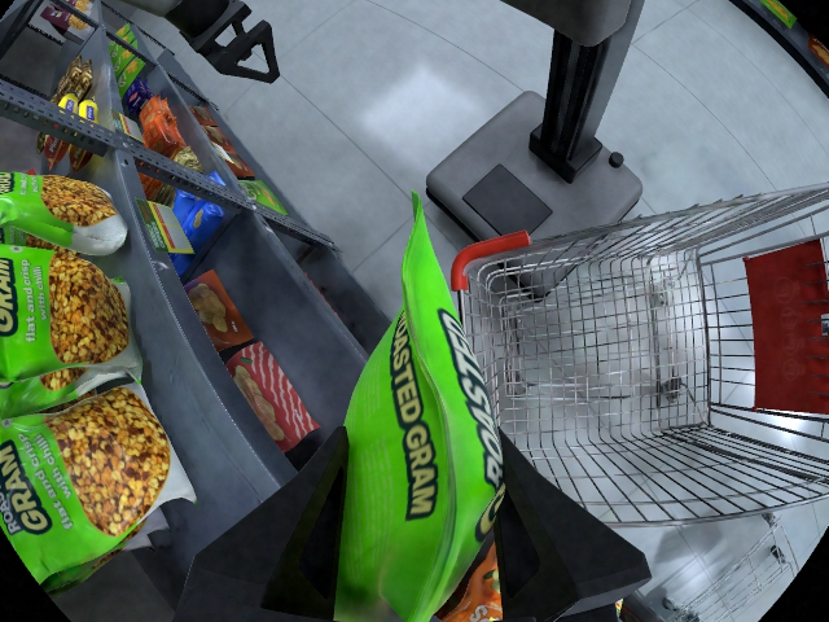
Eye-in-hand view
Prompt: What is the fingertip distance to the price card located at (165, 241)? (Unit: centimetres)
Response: 39.2 cm away.

